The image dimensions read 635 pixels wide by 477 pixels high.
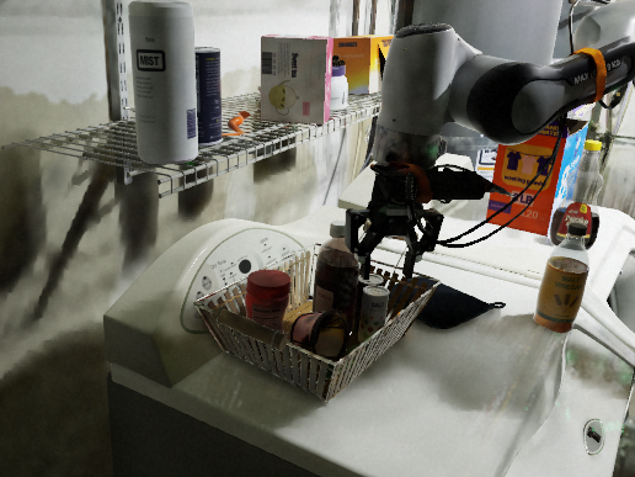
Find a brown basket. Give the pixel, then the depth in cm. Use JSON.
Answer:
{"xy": [272, 339], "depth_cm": 77.6}

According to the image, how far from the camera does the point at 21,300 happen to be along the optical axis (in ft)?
3.386

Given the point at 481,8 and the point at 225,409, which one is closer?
the point at 225,409

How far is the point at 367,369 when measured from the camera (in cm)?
97.2

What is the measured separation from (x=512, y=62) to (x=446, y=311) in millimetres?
492

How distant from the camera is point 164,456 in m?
0.932

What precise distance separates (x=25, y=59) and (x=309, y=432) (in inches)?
27.12

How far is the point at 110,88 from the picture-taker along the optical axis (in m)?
1.112

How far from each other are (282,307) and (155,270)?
0.208m

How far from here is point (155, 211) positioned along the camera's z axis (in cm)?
129.3

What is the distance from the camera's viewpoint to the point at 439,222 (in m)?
0.909

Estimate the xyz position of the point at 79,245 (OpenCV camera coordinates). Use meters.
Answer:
(-0.428, 0.013, 1.123)

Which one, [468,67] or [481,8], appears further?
[481,8]

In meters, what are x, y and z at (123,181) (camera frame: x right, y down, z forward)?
(-0.360, -0.105, 1.167)

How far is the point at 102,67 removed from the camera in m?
1.087

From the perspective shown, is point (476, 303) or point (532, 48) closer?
point (476, 303)

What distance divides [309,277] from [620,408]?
0.569 metres

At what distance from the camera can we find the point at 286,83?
112.6 cm

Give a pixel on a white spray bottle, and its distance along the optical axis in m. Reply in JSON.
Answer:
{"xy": [170, 95], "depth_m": 0.801}
